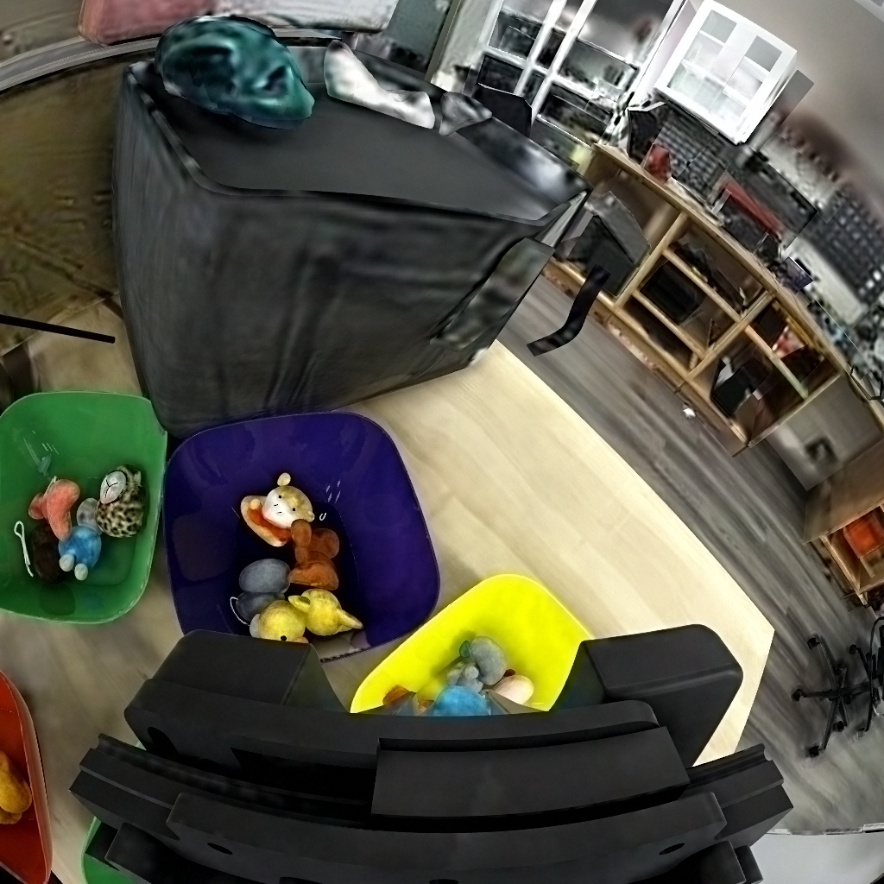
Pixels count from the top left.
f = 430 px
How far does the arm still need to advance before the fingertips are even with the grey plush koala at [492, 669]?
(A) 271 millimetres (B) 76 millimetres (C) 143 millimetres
C
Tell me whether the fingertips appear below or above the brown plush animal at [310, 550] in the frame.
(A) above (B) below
B
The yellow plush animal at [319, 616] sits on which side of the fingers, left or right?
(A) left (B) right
A
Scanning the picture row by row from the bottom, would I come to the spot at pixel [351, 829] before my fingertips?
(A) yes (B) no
A
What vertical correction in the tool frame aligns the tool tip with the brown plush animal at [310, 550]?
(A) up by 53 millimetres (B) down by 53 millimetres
B
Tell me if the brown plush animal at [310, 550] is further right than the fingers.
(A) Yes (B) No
B
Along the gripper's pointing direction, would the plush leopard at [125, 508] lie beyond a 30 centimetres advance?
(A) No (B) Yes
A
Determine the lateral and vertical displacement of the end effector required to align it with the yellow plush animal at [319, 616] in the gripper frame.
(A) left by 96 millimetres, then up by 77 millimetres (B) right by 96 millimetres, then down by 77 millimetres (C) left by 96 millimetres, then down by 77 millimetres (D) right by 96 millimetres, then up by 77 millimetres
C
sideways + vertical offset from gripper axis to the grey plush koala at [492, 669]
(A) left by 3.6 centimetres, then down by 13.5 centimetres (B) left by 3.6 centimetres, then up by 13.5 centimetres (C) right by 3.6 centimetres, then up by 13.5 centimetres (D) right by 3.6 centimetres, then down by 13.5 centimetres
D
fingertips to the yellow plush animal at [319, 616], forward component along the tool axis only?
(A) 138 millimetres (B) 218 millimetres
A
